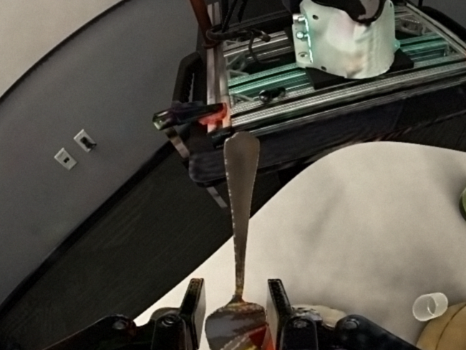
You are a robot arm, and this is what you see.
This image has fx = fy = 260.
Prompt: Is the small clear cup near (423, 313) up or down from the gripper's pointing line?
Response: Down

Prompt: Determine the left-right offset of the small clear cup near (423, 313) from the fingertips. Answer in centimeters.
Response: 16.7 centimeters right

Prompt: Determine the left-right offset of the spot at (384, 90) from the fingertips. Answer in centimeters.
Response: 21.2 centimeters right

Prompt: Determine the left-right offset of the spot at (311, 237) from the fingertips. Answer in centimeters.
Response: 8.1 centimeters right

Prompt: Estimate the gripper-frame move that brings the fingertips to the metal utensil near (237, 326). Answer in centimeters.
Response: 0.1 centimeters right, 5.3 centimeters down and 3.7 centimeters forward

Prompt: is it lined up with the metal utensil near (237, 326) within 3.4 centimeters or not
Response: Nope

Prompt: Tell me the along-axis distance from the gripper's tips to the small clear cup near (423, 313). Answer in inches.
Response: About 1.3 inches

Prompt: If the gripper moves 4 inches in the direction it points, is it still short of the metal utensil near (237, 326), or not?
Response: Nope

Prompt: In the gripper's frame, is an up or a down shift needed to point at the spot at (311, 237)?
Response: Down

